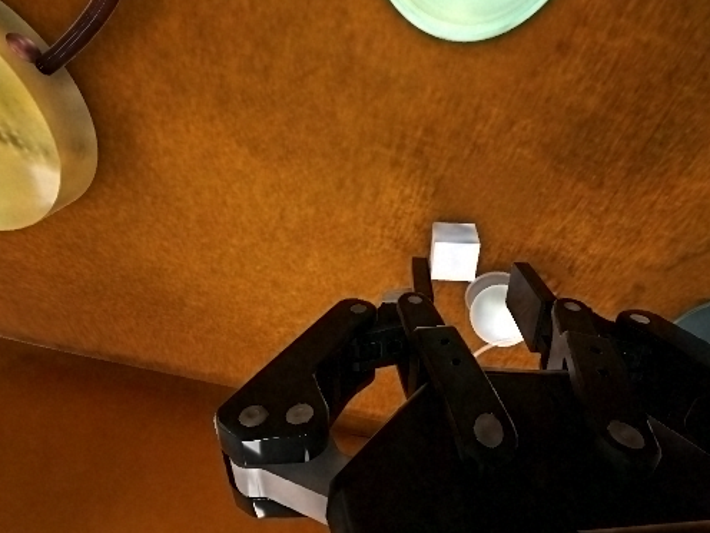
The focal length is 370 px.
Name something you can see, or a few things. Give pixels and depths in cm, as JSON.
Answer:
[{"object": "white block", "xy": [455, 254], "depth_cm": 19.6}]

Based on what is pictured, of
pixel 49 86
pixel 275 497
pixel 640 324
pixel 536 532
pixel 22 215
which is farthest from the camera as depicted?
pixel 22 215

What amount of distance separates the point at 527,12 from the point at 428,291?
0.121 meters

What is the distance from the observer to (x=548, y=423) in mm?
75

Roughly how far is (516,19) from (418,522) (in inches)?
6.96

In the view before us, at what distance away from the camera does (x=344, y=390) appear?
0.383 feet

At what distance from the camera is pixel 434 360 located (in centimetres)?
8.5

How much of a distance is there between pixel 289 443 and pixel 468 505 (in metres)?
0.036

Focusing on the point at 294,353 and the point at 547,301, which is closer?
the point at 294,353

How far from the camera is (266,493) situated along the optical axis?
80 mm

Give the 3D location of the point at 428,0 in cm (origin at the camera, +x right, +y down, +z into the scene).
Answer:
(3.1, -10.7, 15.0)

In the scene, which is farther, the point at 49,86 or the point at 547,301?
the point at 49,86

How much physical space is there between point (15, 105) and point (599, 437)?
24.5 cm

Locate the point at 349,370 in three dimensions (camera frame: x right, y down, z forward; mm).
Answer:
(-1, 35, 126)

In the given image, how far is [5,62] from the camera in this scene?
0.168 meters

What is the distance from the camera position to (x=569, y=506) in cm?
5.9

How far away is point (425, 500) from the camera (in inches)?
2.46

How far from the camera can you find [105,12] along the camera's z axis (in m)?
0.162
